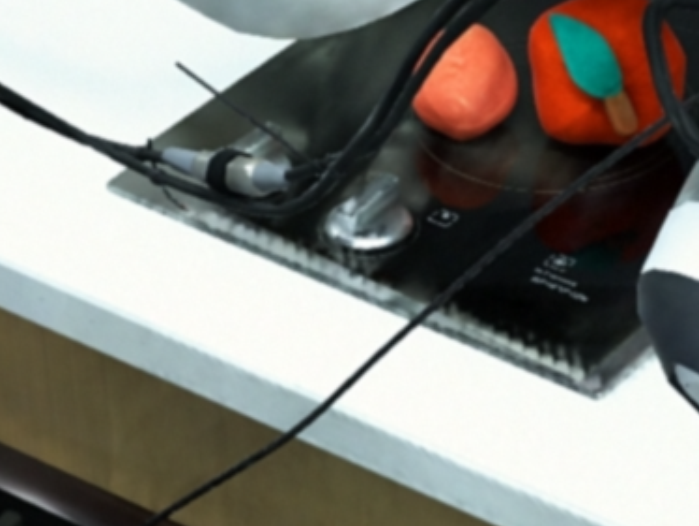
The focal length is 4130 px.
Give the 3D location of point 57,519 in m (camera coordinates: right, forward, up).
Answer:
(-0.146, 2.055, -0.128)

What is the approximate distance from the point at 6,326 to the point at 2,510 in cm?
9.5

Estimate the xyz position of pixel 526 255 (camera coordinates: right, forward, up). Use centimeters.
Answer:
(8.4, 197.3, 0.4)

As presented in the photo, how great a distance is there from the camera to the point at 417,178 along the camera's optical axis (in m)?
2.030

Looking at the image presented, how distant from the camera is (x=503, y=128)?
2.064 meters

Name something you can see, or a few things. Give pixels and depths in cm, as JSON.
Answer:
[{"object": "hob knob", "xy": [376, 221], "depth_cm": 198.7}]

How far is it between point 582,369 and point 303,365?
0.425ft

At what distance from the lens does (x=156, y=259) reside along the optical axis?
1992mm

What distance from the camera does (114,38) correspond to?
2.158 metres

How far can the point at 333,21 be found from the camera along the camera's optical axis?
126.5cm

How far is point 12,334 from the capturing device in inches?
81.06

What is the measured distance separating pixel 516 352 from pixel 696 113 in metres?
0.218

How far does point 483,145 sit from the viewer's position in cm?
205.2

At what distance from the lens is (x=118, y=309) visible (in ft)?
6.429
